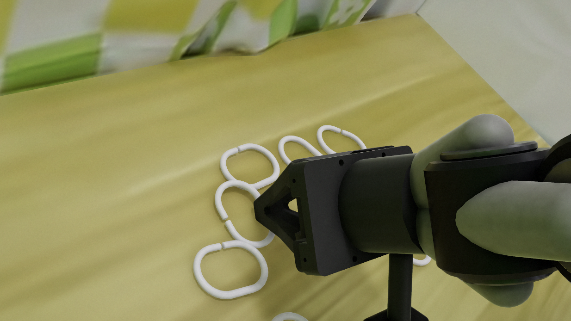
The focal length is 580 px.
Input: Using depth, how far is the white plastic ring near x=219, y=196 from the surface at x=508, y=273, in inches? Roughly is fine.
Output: approx. 9in
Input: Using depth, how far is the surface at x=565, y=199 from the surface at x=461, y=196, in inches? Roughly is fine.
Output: approx. 2in
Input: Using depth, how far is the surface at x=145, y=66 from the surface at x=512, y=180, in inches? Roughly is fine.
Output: approx. 13in
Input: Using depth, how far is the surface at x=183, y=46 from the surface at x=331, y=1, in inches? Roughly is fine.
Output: approx. 8in
